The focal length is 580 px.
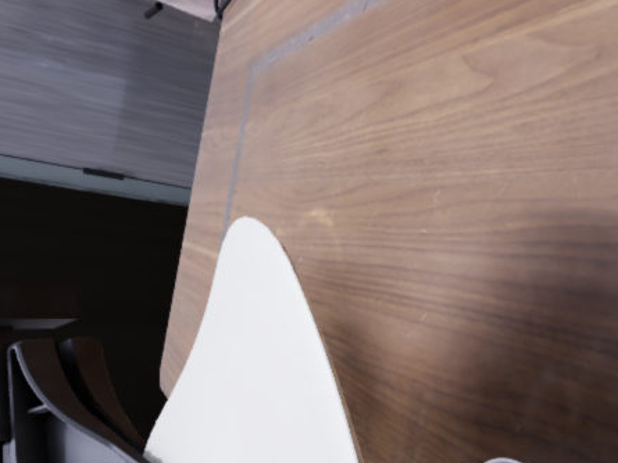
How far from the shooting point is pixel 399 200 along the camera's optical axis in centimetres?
39.2

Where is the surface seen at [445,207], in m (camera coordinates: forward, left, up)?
(0.344, -0.085, 0.016)

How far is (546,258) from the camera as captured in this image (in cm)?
26.7

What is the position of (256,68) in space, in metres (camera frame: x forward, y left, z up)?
(0.739, 0.060, 0.209)

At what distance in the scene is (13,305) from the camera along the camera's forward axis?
393mm

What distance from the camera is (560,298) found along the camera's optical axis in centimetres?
25.6

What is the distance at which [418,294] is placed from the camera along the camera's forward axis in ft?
1.173

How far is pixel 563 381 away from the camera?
0.249 m

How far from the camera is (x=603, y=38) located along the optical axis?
251 millimetres

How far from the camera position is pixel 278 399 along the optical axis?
8.92 inches

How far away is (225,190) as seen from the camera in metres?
0.779

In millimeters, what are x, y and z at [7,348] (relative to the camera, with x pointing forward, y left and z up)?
(350, 162, -63)
